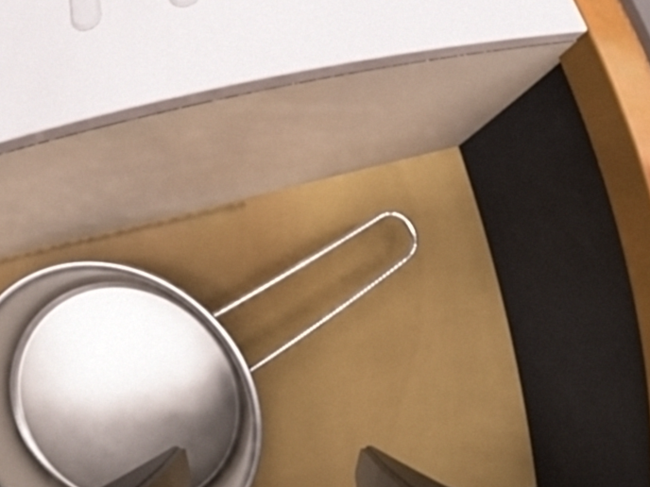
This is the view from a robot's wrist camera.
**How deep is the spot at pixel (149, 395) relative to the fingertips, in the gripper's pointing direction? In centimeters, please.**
5.2 cm

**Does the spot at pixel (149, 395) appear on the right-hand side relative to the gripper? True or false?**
False

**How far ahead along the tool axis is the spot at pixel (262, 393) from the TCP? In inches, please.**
2.2 in

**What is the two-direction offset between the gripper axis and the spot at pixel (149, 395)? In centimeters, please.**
Left 4.4 cm, down 3.8 cm

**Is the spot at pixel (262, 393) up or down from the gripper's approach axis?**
Down

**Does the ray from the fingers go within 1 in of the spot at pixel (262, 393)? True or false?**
False

